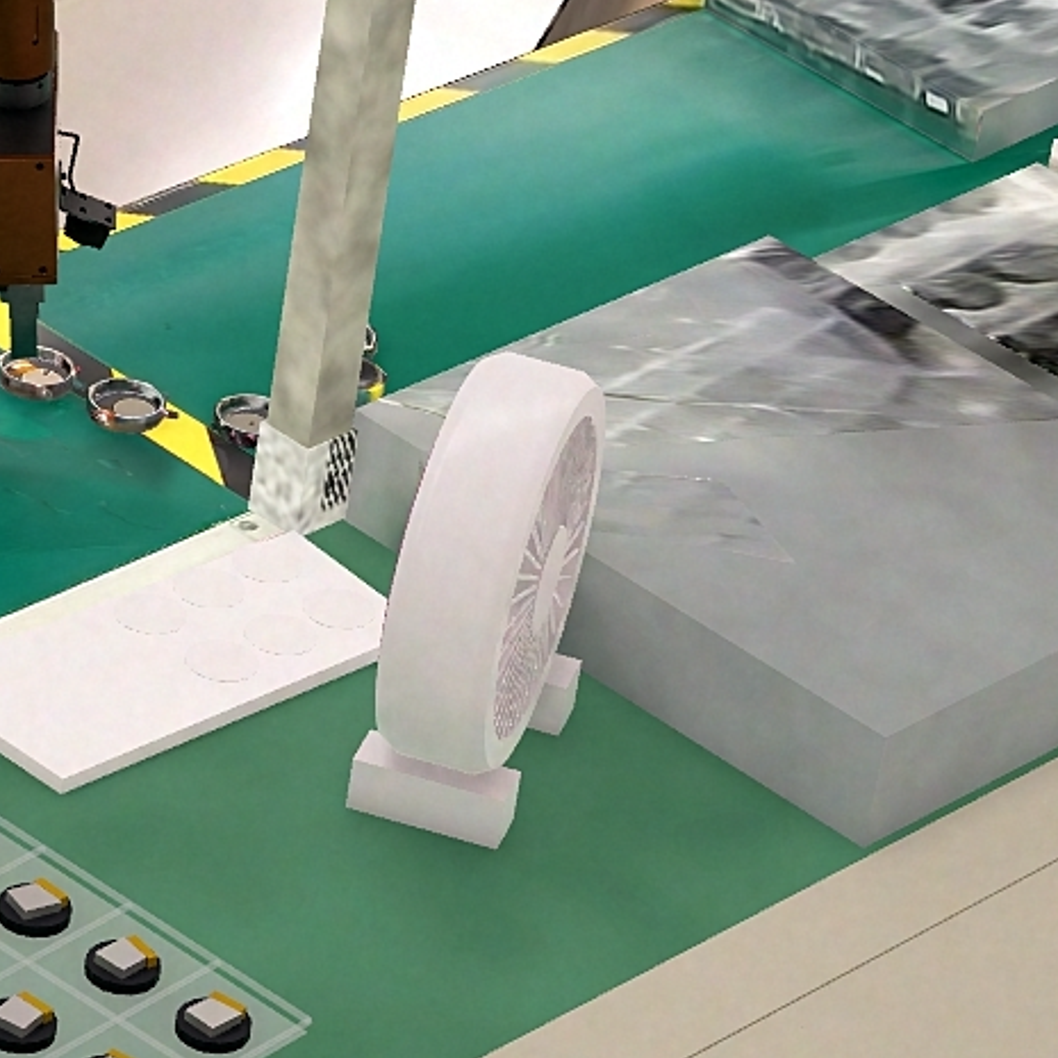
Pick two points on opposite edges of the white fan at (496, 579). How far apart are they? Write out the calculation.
Actual size ≈ 26.6 cm
Opposite edges: (441, 834), (543, 362)
Size in the image = √((543 − 441)² + (834 − 362)²) = 483 px
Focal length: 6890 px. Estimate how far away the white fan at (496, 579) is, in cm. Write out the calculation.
Distance = focal length × actual size ÷ size in the image = 6890 × 26.6 ÷ 483 = 379.4 cm
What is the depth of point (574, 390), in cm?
371.9
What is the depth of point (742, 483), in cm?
398.0
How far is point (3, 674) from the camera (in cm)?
381.4
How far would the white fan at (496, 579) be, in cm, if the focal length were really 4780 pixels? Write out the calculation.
Distance = focal length × actual size ÷ size in the image = 4780 × 26.6 ÷ 483 = 263.2 cm
